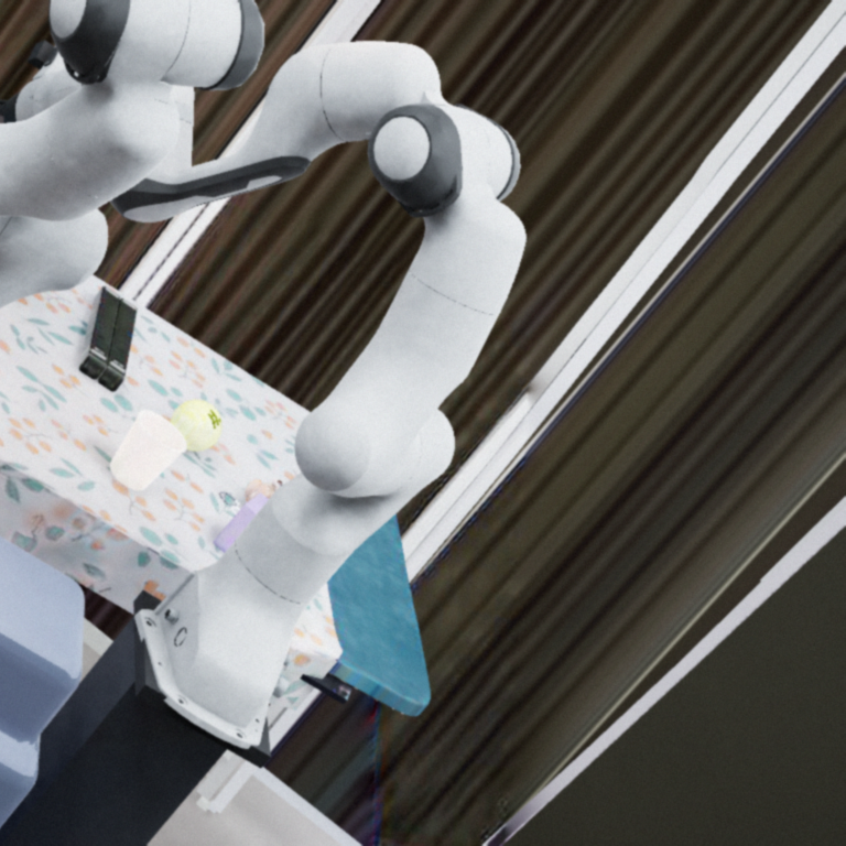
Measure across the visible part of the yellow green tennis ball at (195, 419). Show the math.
True size ≈ 6.9 cm
Edge pixels: (184, 402), (212, 445)
Apparent size = √((212 - 184)² + (445 - 402)²) = 51 px
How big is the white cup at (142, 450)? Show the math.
True size ≈ 10.2 cm
Edge pixels: (115, 477), (170, 423)
Apparent size = √((170 - 115)² + (477 - 423)²) = 77 px
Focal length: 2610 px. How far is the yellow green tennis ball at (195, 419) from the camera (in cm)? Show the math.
Depth = focal length · true size / apparent size = 2610 · 6.9 / 51 = 353.1 cm
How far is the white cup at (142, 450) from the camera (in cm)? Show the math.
Depth = focal length · true size / apparent size = 2610 · 10.2 / 77 = 345.7 cm
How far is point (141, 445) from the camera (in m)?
3.243
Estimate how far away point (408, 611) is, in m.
3.533
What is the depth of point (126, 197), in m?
3.006
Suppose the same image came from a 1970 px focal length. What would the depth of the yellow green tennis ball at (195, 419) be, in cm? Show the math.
Depth = focal length · true size / apparent size = 1970 · 6.9 / 51 = 266.5 cm
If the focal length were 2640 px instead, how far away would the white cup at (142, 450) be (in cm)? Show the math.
Depth = focal length · true size / apparent size = 2640 · 10.2 / 77 = 349.7 cm
